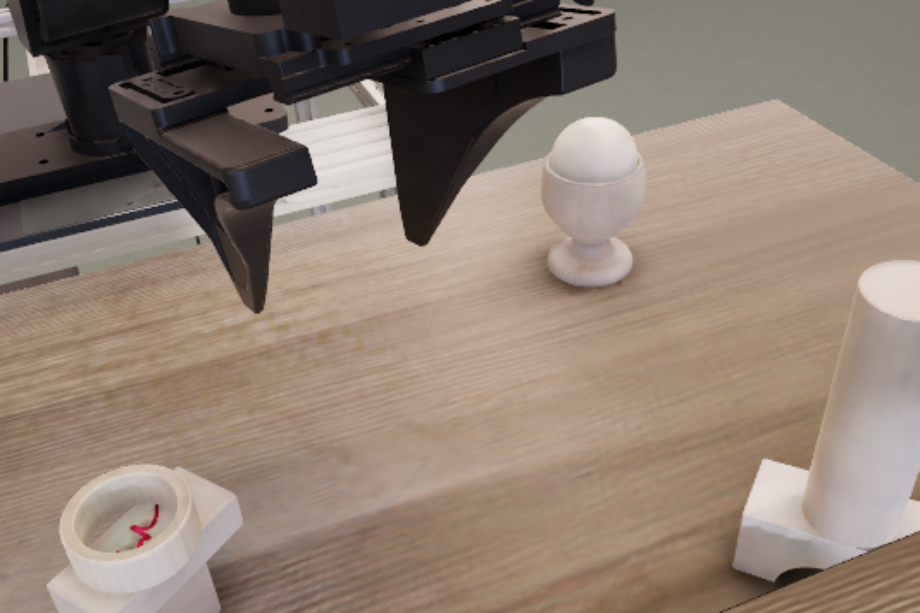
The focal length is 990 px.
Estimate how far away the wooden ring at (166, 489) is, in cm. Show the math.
Real size ≈ 4.1 cm
Opposite edges: (69, 556), (194, 501)
Apparent size = √((194 − 69)² + (556 − 501)²) = 137 px
Distance = focal length × real size / apparent size = 990 × 4.1 / 137 = 29.6 cm
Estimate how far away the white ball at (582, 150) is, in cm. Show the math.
Real size ≈ 3.9 cm
Opposite edges: (551, 150), (637, 150)
Apparent size = 637 − 551 = 86 px
Distance = focal length × real size / apparent size = 990 × 3.9 / 86 = 44.9 cm
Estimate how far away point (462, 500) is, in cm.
38.7
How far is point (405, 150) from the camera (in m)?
0.345
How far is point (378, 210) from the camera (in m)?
0.567
